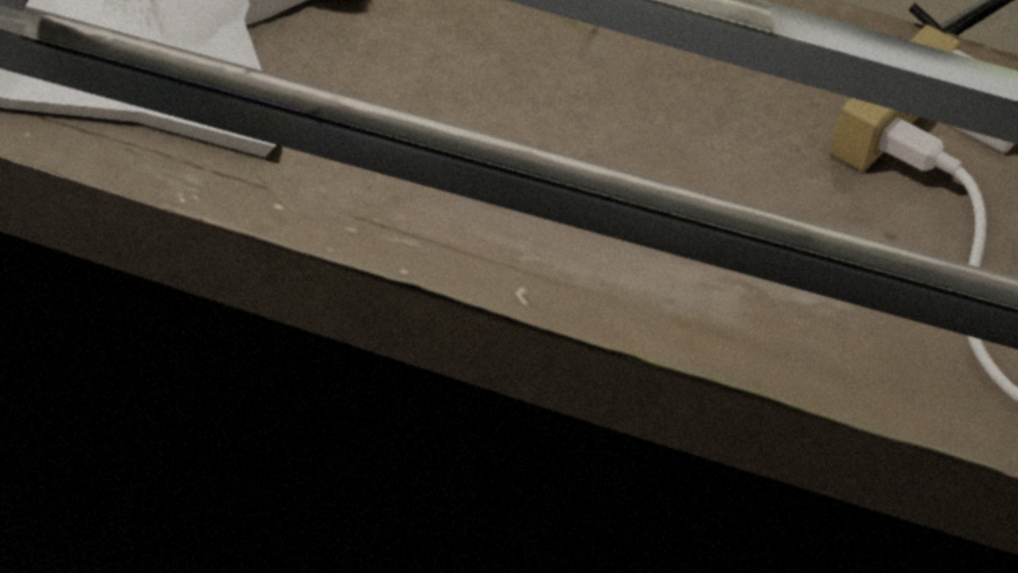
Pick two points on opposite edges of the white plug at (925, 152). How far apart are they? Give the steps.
True span ≈ 4.6 cm
Endpoints: (883, 130), (957, 168)
Apparent span = √((957 − 883)² + (168 − 130)²) = 83 px
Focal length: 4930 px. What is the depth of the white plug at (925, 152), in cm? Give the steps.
Depth = focal length × true span ÷ apparent span = 4930 × 4.6 ÷ 83 = 273.2 cm
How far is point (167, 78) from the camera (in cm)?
254.1
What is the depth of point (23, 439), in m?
2.833
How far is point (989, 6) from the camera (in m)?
3.098
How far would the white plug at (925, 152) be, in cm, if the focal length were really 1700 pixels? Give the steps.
Depth = focal length × true span ÷ apparent span = 1700 × 4.6 ÷ 83 = 94.2 cm
